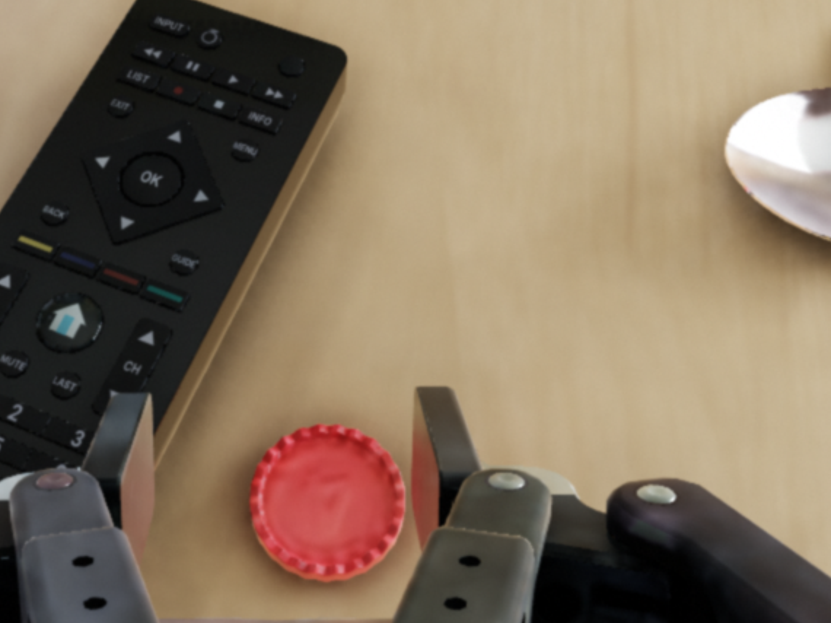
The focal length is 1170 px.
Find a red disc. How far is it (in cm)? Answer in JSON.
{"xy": [322, 473], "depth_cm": 24.5}
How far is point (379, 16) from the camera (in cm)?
30.8
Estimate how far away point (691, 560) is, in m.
0.136
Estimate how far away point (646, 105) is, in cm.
29.3
